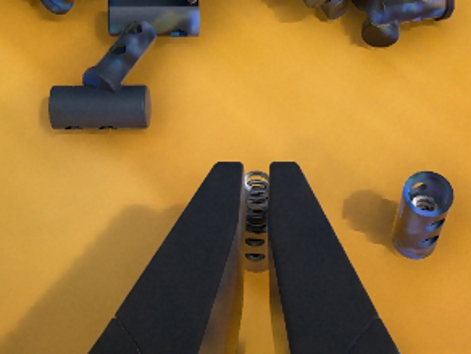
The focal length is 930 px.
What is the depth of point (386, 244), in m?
0.170
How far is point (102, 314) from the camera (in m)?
0.163
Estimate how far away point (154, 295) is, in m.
0.109
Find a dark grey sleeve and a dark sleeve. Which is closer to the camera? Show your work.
Dark grey sleeve: pixel (92, 107), depth ≈ 17.5 cm
Dark sleeve: pixel (413, 219), depth ≈ 15.4 cm
Depths: 15.4 < 17.5
Closer: dark sleeve
